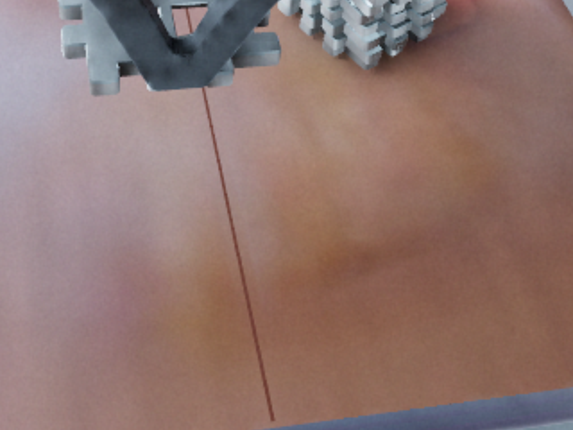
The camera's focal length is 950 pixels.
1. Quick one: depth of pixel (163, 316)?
It's about 300 mm away.
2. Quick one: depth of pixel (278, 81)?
It's about 363 mm away.
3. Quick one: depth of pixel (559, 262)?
It's about 330 mm away.
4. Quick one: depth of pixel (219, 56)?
It's about 216 mm away.
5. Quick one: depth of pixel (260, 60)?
It's about 234 mm away.
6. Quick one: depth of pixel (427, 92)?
It's about 369 mm away.
